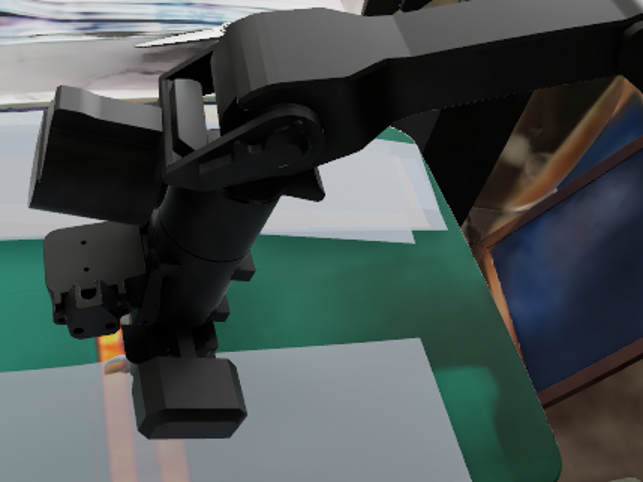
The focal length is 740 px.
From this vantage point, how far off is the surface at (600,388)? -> 1.664 m.
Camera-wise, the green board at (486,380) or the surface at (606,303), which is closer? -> The green board at (486,380).
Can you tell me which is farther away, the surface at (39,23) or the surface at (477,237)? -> The surface at (477,237).
